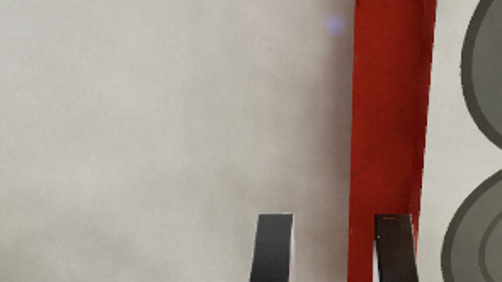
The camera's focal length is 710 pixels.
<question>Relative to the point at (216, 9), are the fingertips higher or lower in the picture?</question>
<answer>lower</answer>
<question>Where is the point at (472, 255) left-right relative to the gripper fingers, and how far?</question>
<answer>right 33 mm</answer>
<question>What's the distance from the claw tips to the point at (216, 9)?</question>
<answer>71 mm</answer>
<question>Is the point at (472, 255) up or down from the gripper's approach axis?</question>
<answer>down</answer>
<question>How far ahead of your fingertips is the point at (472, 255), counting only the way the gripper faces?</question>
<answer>20 mm</answer>
